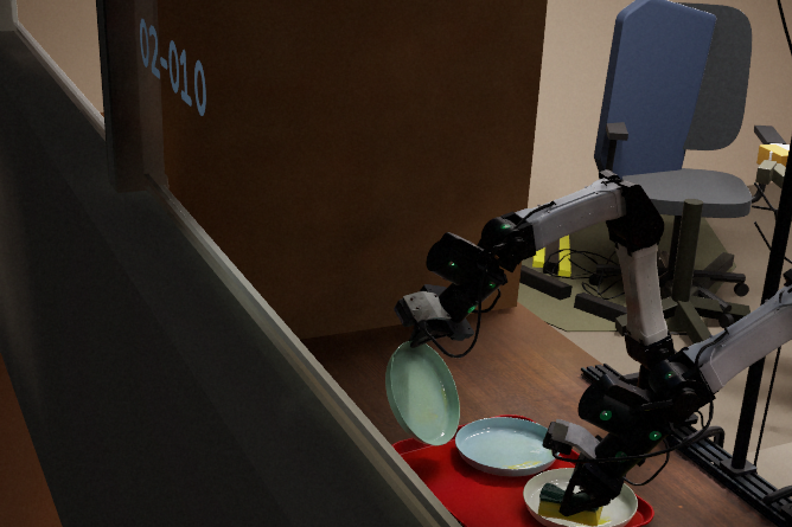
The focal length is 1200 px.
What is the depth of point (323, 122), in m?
2.313
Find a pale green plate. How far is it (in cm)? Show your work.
Pixel: (417, 392)
Endpoints: (402, 343), (442, 445)
Size in the image = √((442 - 402)² + (445 - 343)²) = 110 px
Real size ≈ 18.5 cm
Distance from the camera = focal length × real size / size in the image = 1200 × 18.5 / 110 = 201.8 cm
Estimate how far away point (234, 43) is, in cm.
217.1
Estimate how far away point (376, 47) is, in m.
2.298
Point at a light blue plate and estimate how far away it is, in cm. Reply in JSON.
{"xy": [518, 443], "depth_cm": 212.9}
